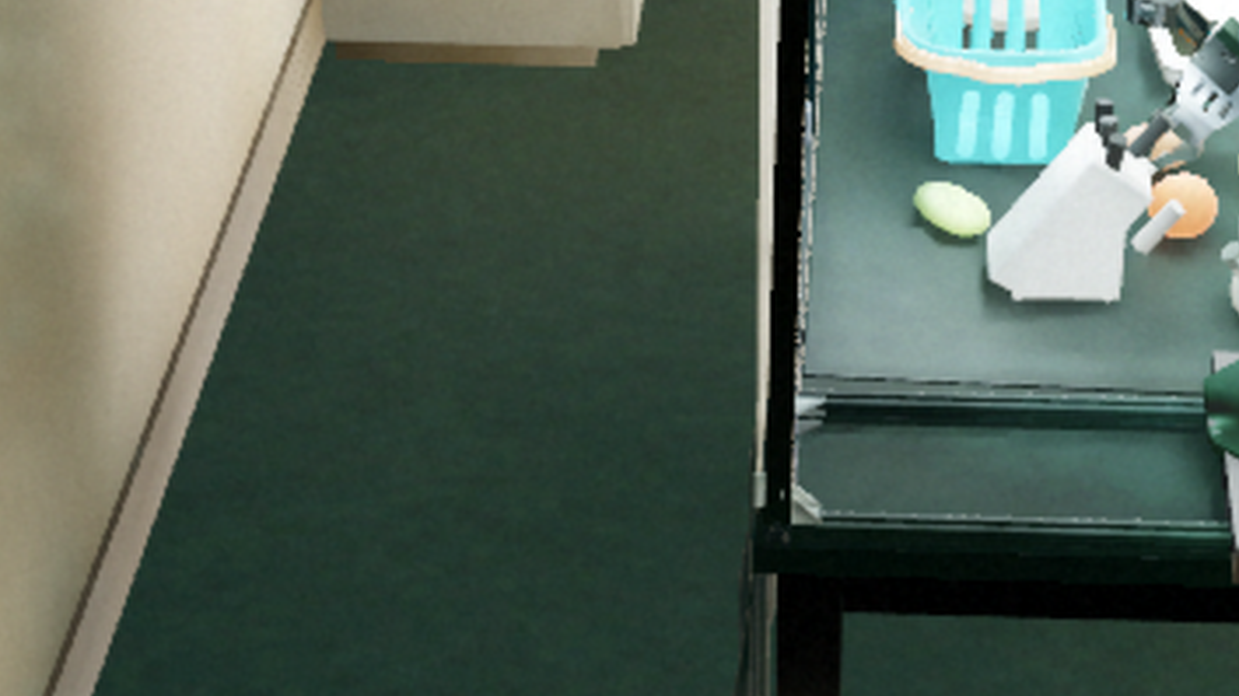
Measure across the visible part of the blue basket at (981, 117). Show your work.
True size ≈ 19.4 cm
Edge pixels: (896, 43), (1116, 43)
Apparent size = 1116 - 896 = 220 px
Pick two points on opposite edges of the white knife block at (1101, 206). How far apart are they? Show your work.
True size ≈ 15.0 cm
Edge pixels: (1026, 297), (1143, 157)
Apparent size = √((1143 - 1026)² + (297 - 157)²) = 182 px
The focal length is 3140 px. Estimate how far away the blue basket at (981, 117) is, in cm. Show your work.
Distance = focal length · true size / apparent size = 3140 · 19.4 / 220 = 276.9 cm
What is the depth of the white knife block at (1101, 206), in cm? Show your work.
Distance = focal length · true size / apparent size = 3140 · 15.0 / 182 = 258.8 cm
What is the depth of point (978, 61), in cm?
270.4
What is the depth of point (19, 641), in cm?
309.1
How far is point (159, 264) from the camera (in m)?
3.648
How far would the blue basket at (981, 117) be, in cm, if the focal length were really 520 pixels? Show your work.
Distance = focal length · true size / apparent size = 520 · 19.4 / 220 = 45.9 cm
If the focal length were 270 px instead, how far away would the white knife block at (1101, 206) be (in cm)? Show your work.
Distance = focal length · true size / apparent size = 270 · 15.0 / 182 = 22.3 cm
